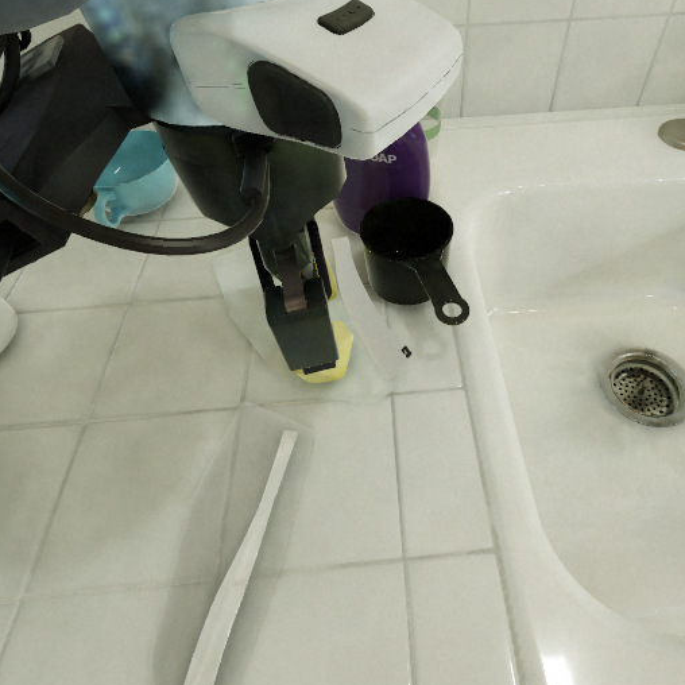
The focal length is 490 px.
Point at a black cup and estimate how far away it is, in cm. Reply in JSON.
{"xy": [424, 247], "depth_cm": 45.4}
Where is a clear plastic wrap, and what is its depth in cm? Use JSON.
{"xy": [251, 461], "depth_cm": 32.9}
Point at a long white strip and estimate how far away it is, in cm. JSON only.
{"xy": [206, 677], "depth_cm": 25.1}
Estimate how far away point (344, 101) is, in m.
0.139
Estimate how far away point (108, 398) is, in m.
0.366
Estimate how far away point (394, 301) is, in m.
0.414
